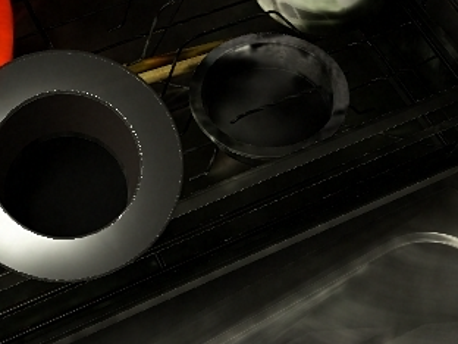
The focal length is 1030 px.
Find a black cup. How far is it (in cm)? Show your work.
Pixel: (260, 86)
Opposite edges: (196, 122), (338, 64)
Size in pixels = √((338 - 196)² + (122 - 64)²) = 153 px
Actual size ≈ 7.4 cm
Distance = focal length · actual size / size in pixels = 1030 · 7.4 / 153 = 49.8 cm
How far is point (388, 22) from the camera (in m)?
0.595
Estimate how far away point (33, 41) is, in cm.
58.8
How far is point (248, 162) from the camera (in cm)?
46.9
